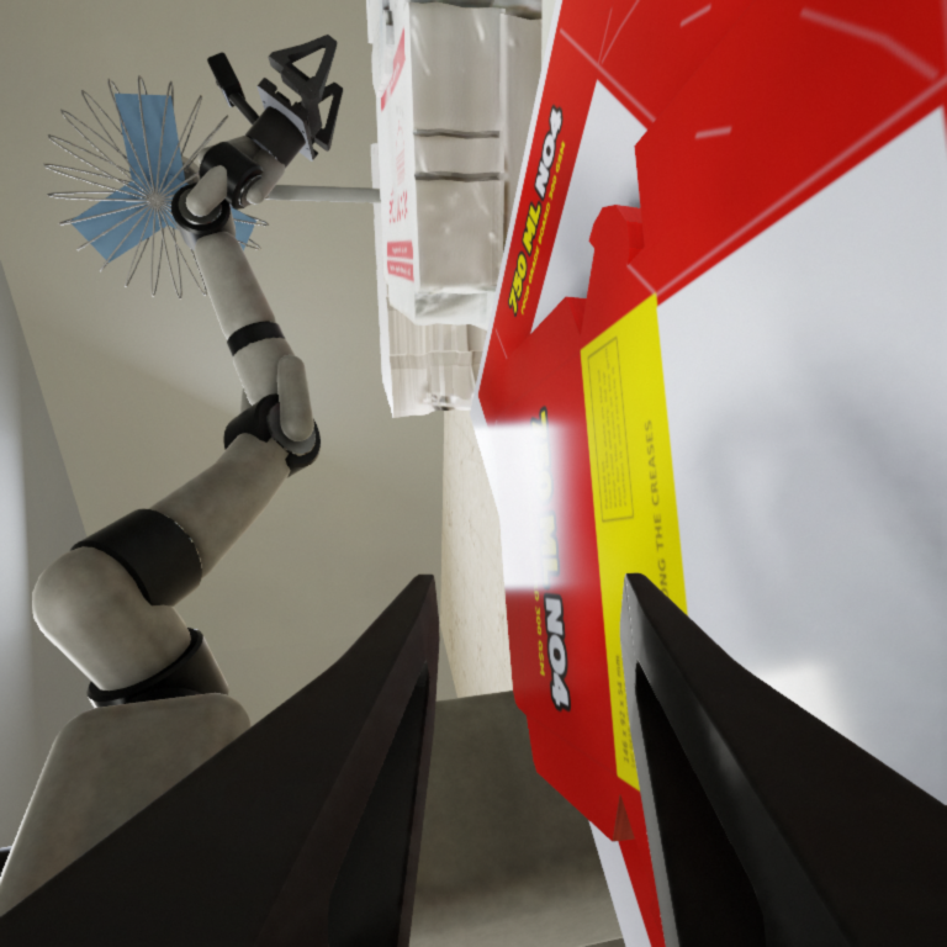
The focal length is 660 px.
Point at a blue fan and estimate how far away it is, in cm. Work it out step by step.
Position in the image: (110, 216)
Opposite edges: (122, 253), (142, 78)
Size in pixels = sqrt((142 - 122)^2 + (253 - 78)^2) = 176 px
Physical size ≈ 33.5 cm
Depth = focal length * physical size / size in pixels = 660 * 33.5 / 176 = 125.6 cm
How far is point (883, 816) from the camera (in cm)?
5.2
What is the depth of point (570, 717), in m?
0.271
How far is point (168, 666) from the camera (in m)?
0.534
